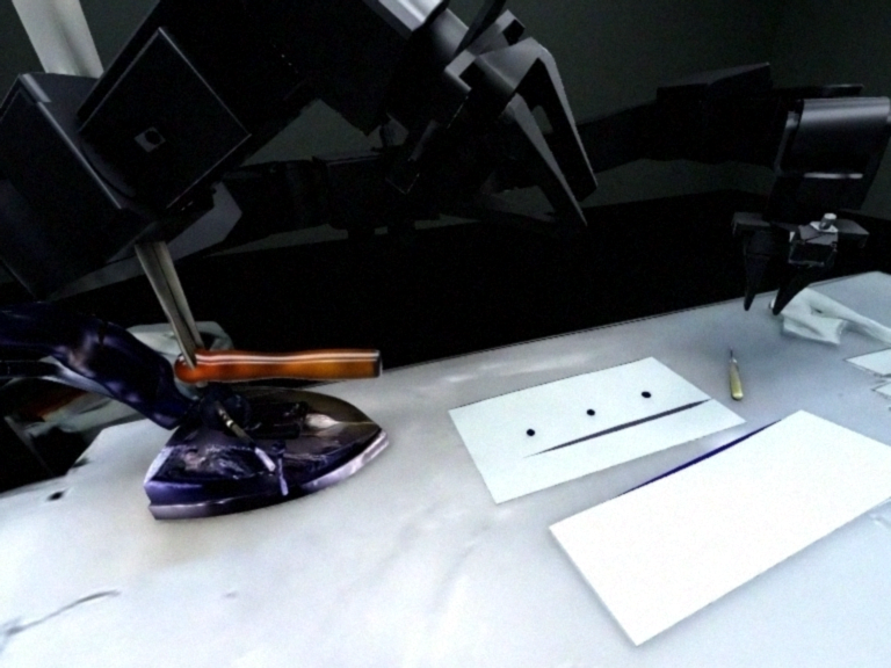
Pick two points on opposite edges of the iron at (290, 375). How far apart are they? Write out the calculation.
Real size ≈ 18.4 cm
Edge pixels: (178, 380), (381, 371)
Size in the image = sqrt((381 - 178)^2 + (380 - 371)^2) = 203 px
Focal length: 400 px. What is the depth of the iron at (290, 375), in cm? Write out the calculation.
Distance = focal length * real size / size in the image = 400 * 18.4 / 203 = 36.3 cm
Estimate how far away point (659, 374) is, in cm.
52.0
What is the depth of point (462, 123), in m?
0.235
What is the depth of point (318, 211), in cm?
67.3
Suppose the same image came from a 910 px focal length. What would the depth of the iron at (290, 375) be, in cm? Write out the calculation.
Distance = focal length * real size / size in the image = 910 * 18.4 / 203 = 82.5 cm
